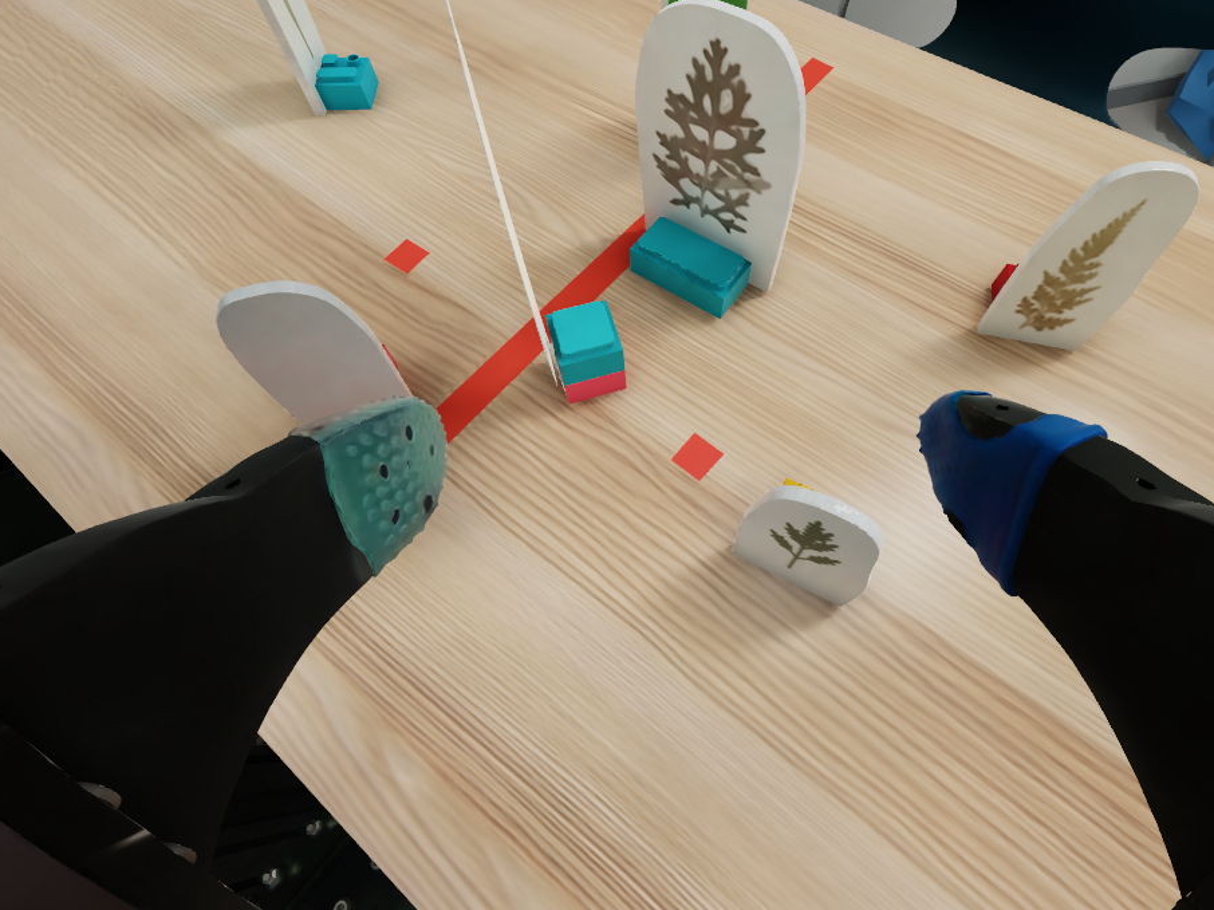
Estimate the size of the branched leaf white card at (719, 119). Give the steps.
Actual size ≈ 15.2 cm
Opposite edges: (713, 316), (723, 3)
Apparent size = √((723 - 713)² + (316 - 3)²) = 313 px
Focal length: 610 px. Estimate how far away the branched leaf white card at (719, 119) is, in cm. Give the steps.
Distance from the camera = focal length × actual size / apparent size = 610 × 15.2 / 313 = 29.6 cm
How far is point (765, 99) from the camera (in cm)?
25.9
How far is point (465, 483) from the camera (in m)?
0.30
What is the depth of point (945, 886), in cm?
22.6
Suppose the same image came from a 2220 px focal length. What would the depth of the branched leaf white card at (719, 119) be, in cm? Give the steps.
Distance from the camera = focal length × actual size / apparent size = 2220 × 15.2 / 313 = 107.8 cm
